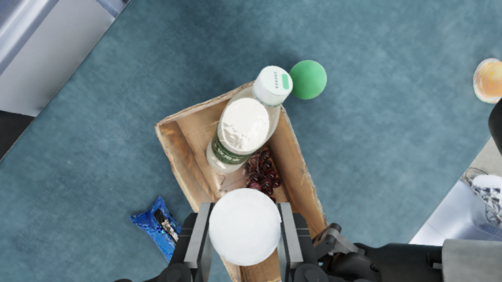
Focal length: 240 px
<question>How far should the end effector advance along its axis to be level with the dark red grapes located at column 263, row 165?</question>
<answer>250 millimetres.</answer>
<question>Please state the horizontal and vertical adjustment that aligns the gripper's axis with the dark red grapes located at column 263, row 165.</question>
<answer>Right by 25 millimetres and down by 121 millimetres.</answer>
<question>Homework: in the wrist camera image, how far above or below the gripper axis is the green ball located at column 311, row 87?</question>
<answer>Up by 6 millimetres.</answer>
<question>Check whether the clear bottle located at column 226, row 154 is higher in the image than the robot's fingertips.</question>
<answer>Yes.</answer>
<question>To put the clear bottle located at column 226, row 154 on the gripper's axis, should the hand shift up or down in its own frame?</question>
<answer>Down.</answer>
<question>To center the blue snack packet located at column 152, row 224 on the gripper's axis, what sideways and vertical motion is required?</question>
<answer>Left by 159 millimetres and down by 201 millimetres.</answer>
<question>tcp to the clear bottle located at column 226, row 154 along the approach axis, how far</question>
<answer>178 millimetres.</answer>
